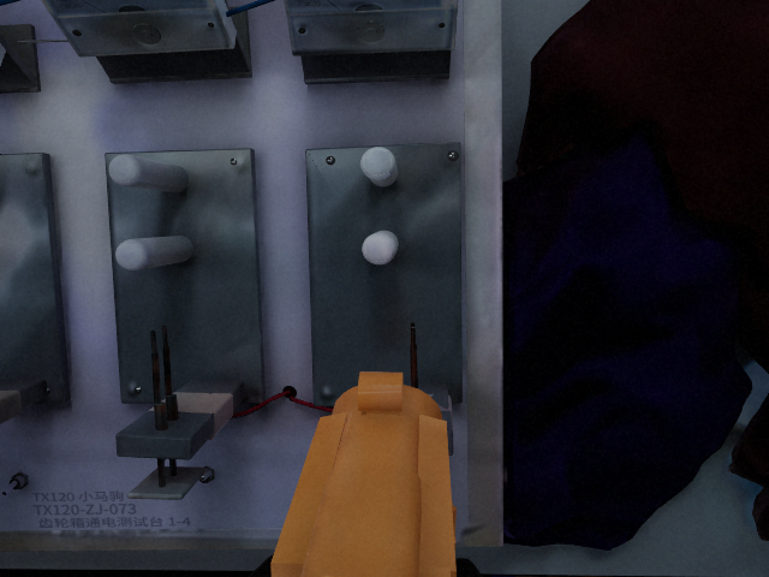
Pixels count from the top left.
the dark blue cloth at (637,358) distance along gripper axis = 8.7 inches
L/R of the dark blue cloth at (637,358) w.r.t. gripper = right
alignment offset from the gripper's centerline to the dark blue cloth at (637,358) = right 5.2 inches, down 2.2 inches
